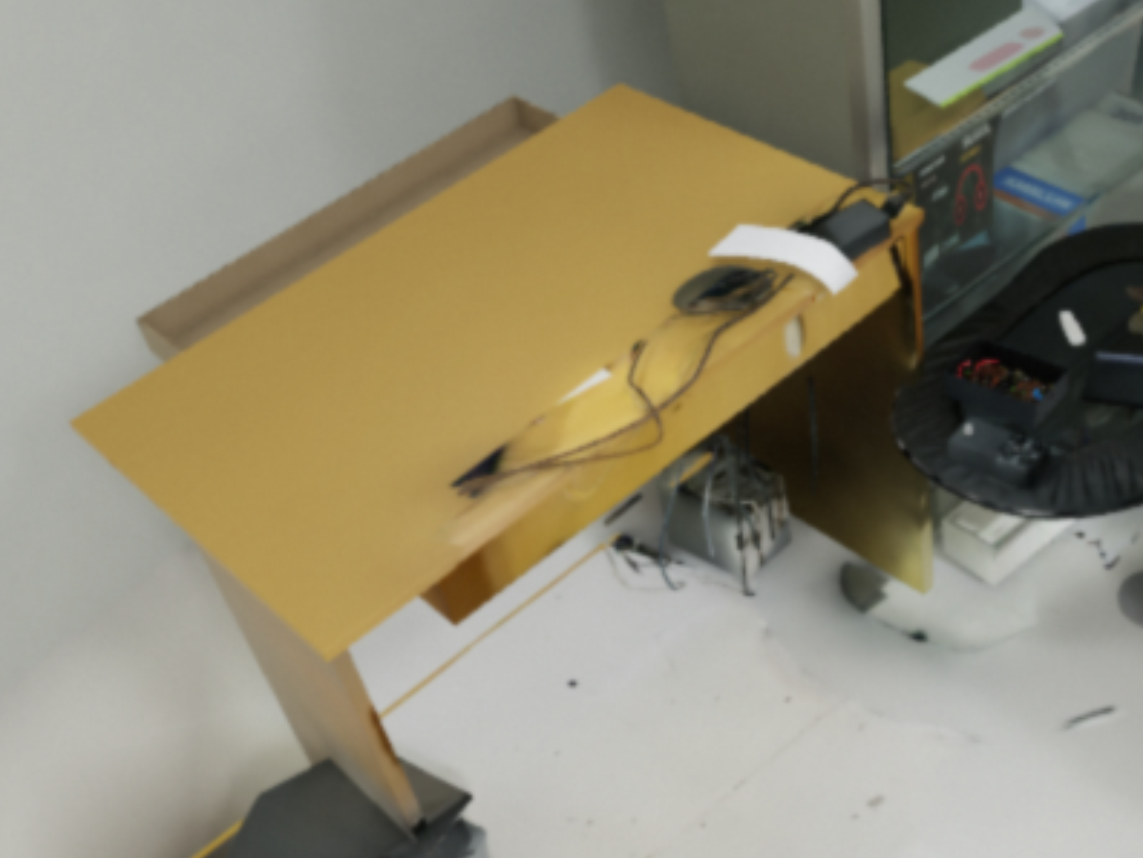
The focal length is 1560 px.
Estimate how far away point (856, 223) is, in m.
2.024
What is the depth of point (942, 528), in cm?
260.9
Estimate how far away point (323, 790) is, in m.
2.058
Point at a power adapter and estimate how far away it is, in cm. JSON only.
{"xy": [853, 234], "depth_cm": 200.7}
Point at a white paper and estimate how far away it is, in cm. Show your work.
Pixel: (827, 272)
Endpoints: (728, 235), (857, 275)
Size in the image = sqrt((857 - 728)^2 + (275 - 235)^2) = 135 px
Real size: about 18.7 cm
Distance from the camera = focal length * real size / size in the image = 1560 * 18.7 / 135 = 216.1 cm
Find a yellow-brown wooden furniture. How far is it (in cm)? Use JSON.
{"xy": [534, 536], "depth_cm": 185.4}
